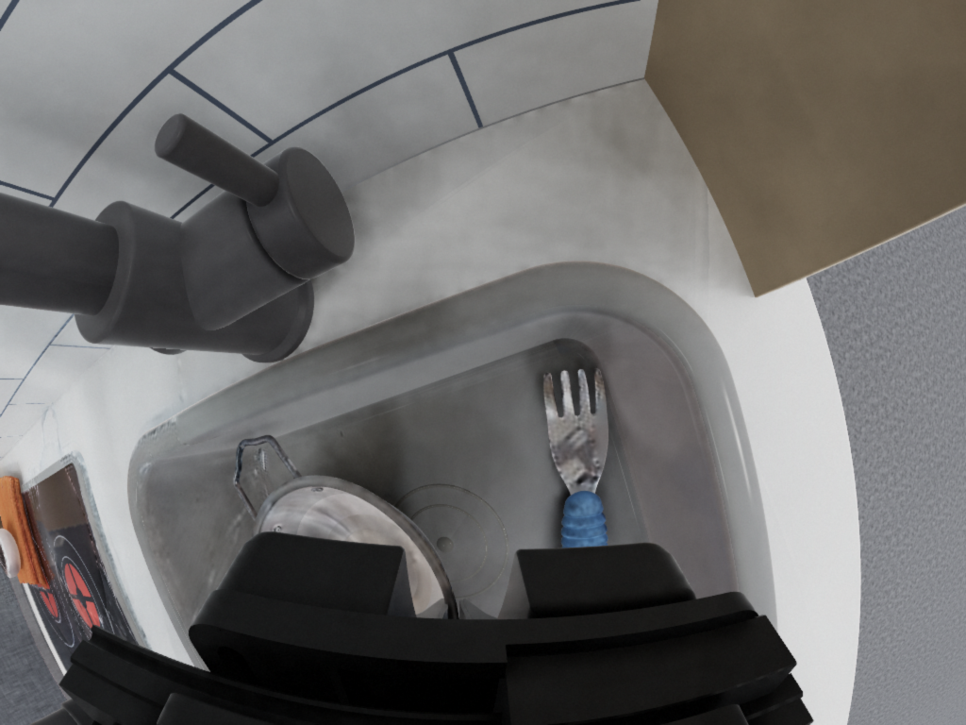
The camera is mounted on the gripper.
Input: The gripper tips — how far from the fork at [584, 460]? [inches] Round it. Leave out the unit.
Output: 3
